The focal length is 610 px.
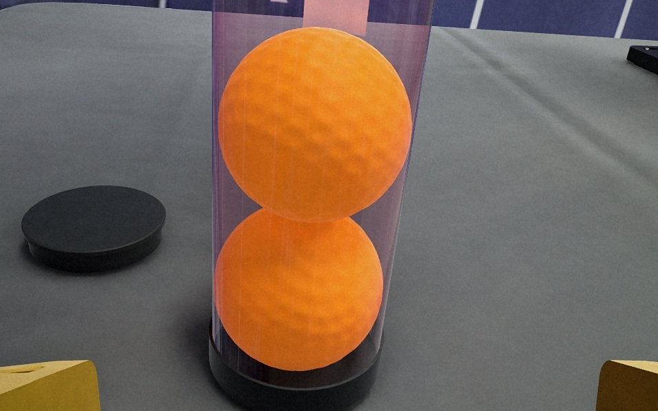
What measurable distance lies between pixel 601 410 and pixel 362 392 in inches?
2.20

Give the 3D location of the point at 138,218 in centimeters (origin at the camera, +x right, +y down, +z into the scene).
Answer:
(-5.9, 0.4, 18.7)

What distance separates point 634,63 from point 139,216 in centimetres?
43.2

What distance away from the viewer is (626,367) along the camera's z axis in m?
0.088

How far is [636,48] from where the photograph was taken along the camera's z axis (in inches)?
18.99

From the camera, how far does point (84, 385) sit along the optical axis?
8.9 centimetres

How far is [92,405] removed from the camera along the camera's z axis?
0.092m

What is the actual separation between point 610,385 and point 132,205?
149 mm

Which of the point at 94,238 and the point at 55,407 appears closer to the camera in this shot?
the point at 55,407

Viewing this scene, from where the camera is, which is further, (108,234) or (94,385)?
(108,234)

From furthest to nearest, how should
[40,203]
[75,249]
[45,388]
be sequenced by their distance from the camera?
[40,203] > [75,249] > [45,388]

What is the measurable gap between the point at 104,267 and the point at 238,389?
6.5 centimetres

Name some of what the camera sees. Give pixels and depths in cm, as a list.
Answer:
- clear plastic tube [307,49]: 9.6 cm
- black round tube cap [56,220]: 18.2 cm

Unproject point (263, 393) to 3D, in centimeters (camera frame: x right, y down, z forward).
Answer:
(-1.4, 4.0, 13.0)

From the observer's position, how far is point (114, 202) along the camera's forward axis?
0.640ft

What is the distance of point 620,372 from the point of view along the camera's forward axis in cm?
9.0

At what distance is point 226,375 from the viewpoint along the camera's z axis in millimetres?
135

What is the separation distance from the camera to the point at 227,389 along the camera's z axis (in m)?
0.136
